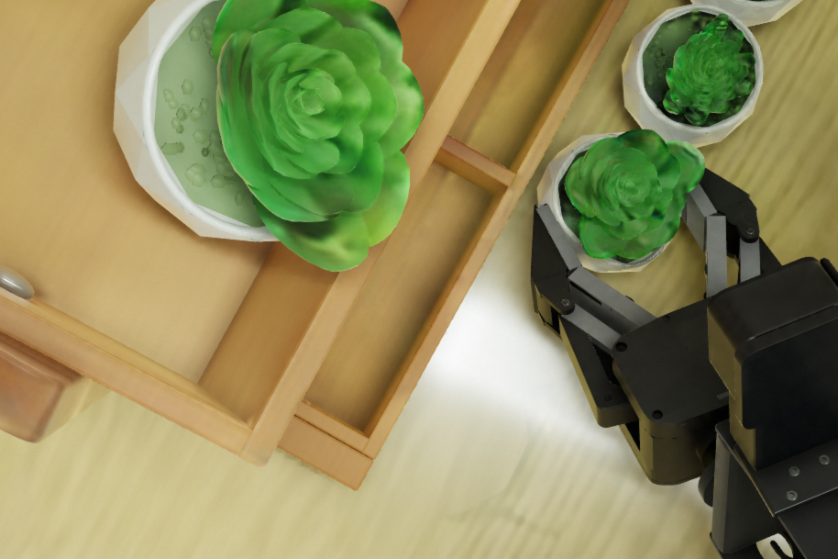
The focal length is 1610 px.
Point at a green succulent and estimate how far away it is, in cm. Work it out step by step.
Position in the image: (668, 62)
Edges: (637, 122), (749, 29)
Size in the image = √((749 - 637)² + (122 - 29)²) = 146 px
Actual size ≈ 6.3 cm
Distance from the camera = focal length × actual size / size in the image = 1610 × 6.3 / 146 = 69.5 cm
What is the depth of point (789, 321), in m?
0.531
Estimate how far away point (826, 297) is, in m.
0.534
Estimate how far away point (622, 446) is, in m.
0.750
